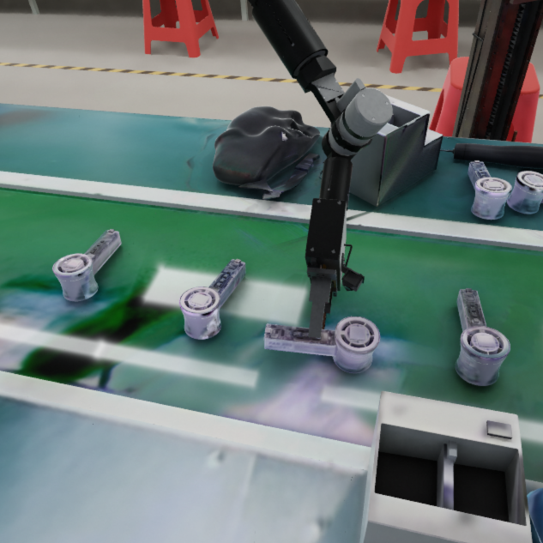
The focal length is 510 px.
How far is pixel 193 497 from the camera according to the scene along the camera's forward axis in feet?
1.847

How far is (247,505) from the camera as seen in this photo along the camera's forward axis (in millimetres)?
554

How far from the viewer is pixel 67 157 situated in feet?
3.657

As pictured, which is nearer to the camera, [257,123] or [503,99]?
[257,123]

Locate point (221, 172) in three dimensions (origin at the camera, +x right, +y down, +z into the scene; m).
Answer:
(-0.096, -0.190, 0.971)

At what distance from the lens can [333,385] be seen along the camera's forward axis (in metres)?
0.668

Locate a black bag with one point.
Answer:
(257, 142)

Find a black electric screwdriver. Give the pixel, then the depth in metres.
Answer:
(512,159), 0.976 metres

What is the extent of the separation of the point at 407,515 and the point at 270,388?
0.967ft

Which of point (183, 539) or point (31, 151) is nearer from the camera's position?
point (183, 539)

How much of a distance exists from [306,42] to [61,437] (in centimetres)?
61.3

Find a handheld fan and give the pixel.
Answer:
(349, 333)

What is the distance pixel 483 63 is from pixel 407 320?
98.3 cm

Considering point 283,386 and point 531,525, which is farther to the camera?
point 283,386

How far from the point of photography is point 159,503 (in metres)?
0.561

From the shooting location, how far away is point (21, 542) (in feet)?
1.766

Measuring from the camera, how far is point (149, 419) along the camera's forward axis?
2.093ft

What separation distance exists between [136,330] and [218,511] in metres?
0.302

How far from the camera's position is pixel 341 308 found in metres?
0.764

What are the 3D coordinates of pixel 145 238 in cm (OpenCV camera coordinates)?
(-22.7, -6.0, 91.0)
